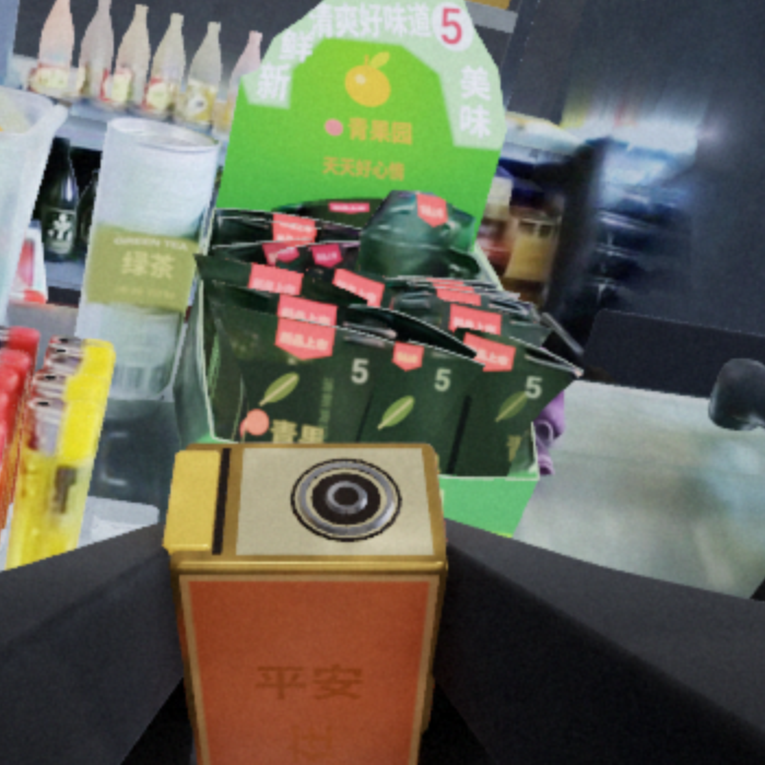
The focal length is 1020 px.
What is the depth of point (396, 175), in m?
0.504
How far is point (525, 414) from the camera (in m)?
0.424
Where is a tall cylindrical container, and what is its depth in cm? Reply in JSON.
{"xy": [119, 309], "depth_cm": 48.9}
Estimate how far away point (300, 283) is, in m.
0.425
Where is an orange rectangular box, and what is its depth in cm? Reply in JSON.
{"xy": [320, 669], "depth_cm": 6.9}
